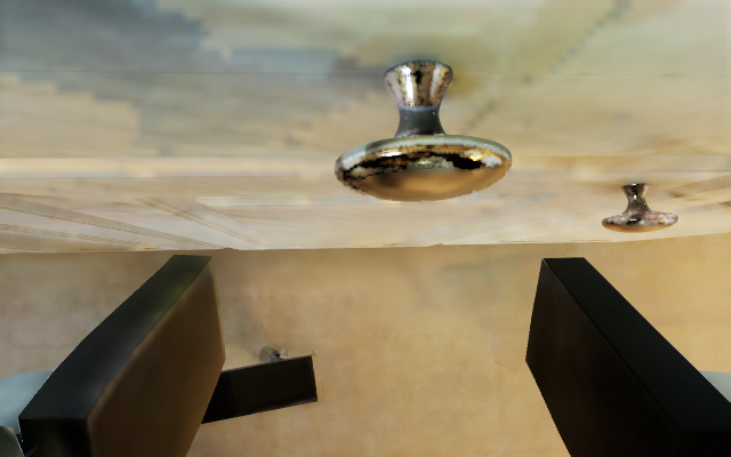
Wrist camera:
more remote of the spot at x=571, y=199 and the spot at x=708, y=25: The spot at x=571, y=199
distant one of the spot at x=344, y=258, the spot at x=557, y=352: The spot at x=344, y=258
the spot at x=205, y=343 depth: 72 mm
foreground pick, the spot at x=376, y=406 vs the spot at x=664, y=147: The spot at x=664, y=147
